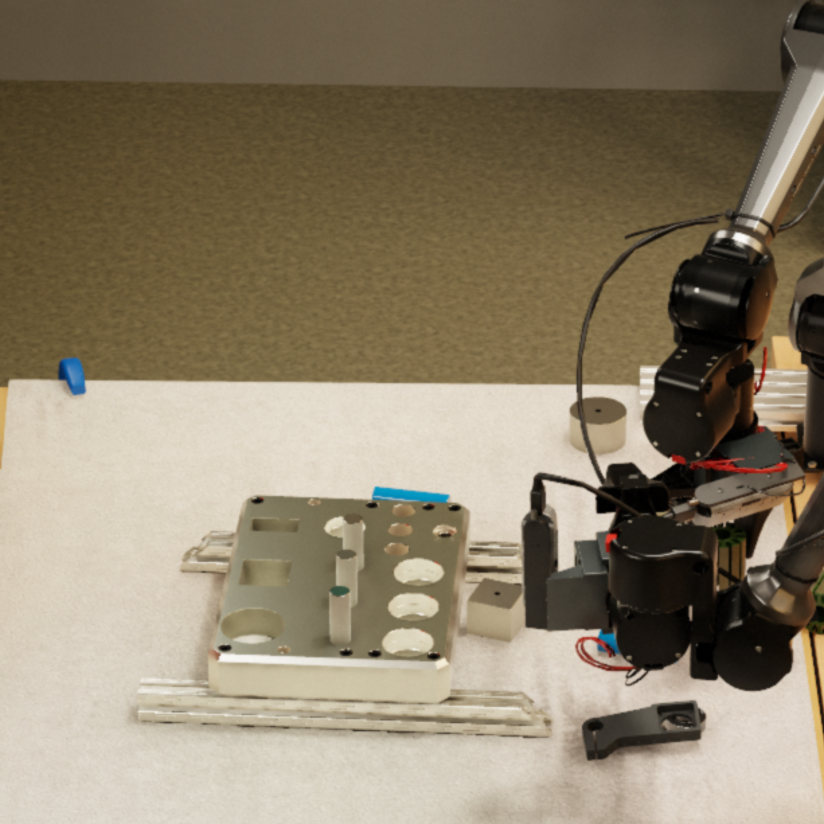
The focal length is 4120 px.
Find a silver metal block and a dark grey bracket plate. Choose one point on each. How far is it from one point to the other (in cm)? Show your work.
Silver metal block: pixel (506, 605), depth ≈ 331.6 cm
Dark grey bracket plate: pixel (620, 725), depth ≈ 320.2 cm
Gap in the image plane ≈ 13.1 cm
Depth gap = 331.6 - 320.2 = 11.4 cm
Total distance = √(gap in the image plane² + depth gap²) = √(13.1² + 11.4²) = 17.4 cm
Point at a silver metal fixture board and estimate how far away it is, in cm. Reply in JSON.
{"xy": [308, 594], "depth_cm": 326.1}
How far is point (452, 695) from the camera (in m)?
3.214
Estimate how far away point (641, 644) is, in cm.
302.1
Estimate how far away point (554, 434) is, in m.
3.618
